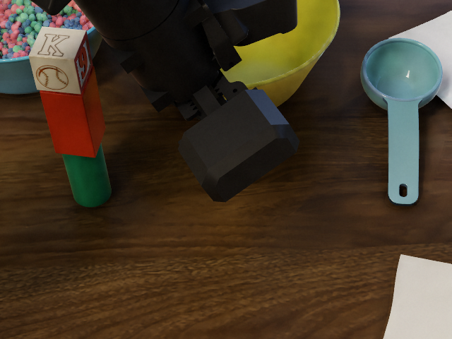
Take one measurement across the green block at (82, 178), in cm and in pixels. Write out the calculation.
True size ≈ 2.8 cm
Opposite edges: (69, 182), (107, 172)
Size in the image = √((107 - 69)² + (182 - 172)²) = 39 px
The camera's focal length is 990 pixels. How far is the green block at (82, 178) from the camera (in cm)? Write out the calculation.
Distance from the camera = focal length · true size / size in the image = 990 · 2.8 / 39 = 71.1 cm
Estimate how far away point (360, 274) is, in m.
0.676
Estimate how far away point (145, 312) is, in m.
0.663
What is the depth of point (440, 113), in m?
0.775
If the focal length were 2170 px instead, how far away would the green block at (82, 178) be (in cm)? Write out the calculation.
Distance from the camera = focal length · true size / size in the image = 2170 · 2.8 / 39 = 155.8 cm
